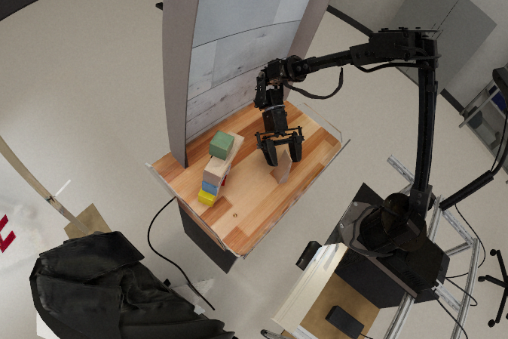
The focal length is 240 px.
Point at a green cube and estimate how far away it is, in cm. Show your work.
Pixel: (216, 148)
Endpoints: (216, 156), (226, 133)
Size in the image = √((226 - 216)² + (156 - 133)²) = 25 px
True size ≈ 3.9 cm
Depth = focal length · true size / size in the image = 240 · 3.9 / 25 = 37.4 cm
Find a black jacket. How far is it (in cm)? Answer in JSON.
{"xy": [169, 330], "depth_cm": 30.6}
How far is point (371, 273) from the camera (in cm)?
68.0
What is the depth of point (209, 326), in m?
0.339
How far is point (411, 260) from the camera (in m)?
0.389
